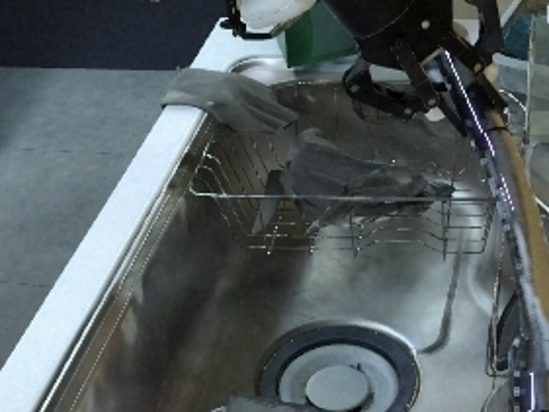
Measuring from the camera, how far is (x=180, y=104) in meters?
1.308

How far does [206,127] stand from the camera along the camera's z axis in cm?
128.1

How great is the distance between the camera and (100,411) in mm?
958

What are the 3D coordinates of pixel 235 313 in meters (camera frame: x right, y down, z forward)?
(-0.051, 0.139, 1.251)

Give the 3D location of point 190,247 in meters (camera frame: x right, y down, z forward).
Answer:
(-0.103, 0.051, 1.193)

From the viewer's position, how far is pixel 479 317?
120.8 cm

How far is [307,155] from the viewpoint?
1.311 metres

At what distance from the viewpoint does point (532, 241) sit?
714 millimetres

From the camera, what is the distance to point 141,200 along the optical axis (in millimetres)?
1143

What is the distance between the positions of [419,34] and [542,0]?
2.033 feet

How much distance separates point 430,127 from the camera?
1.375 m

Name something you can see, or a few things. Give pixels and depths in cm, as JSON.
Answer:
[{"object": "silver faucet", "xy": [536, 387], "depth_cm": 73.9}, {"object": "clear soap pump bottle", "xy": [548, 77], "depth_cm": 112.0}]
